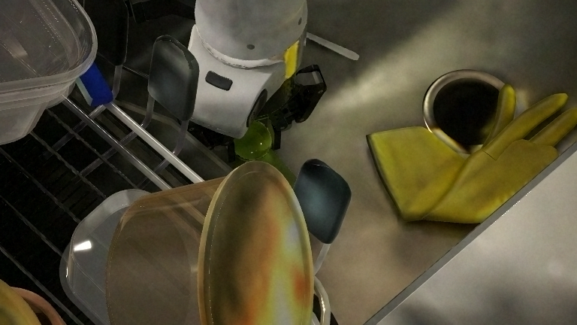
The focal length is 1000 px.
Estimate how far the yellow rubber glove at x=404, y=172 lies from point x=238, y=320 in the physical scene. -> 20.8 inches
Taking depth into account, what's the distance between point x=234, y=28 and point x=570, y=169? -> 10.4 inches
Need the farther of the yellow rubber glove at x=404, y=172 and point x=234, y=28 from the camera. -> the yellow rubber glove at x=404, y=172
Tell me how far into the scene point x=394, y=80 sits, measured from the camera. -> 40.8 inches
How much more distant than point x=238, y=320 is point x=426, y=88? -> 22.3 inches
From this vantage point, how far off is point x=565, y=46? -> 41.8 inches
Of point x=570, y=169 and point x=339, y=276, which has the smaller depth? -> point x=570, y=169
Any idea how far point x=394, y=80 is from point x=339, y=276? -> 8.8 inches
